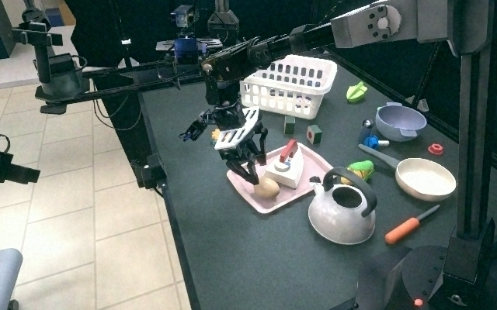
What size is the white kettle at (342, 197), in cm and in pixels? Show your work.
True span ≈ 14.4 cm
Edges: (341, 247), (343, 167)
Span in pixels = √((343 - 341)² + (247 - 167)²) = 80 px
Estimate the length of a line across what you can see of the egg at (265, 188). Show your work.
True span ≈ 4.3 cm
Edges: (259, 195), (274, 180)
Span in pixels = √((274 - 259)² + (195 - 180)²) = 21 px
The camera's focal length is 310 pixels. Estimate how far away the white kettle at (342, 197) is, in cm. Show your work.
Depth = focal length × true span / span in pixels = 310 × 14.4 / 80 = 55.8 cm
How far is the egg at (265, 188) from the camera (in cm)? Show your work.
Depth = focal length × true span / span in pixels = 310 × 4.3 / 21 = 63.5 cm
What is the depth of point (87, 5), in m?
1.009
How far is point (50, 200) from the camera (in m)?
1.654
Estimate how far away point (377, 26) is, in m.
0.265
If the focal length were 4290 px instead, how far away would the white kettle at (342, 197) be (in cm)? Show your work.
Depth = focal length × true span / span in pixels = 4290 × 14.4 / 80 = 772.2 cm
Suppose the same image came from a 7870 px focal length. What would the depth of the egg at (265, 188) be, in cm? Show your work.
Depth = focal length × true span / span in pixels = 7870 × 4.3 / 21 = 1611.5 cm
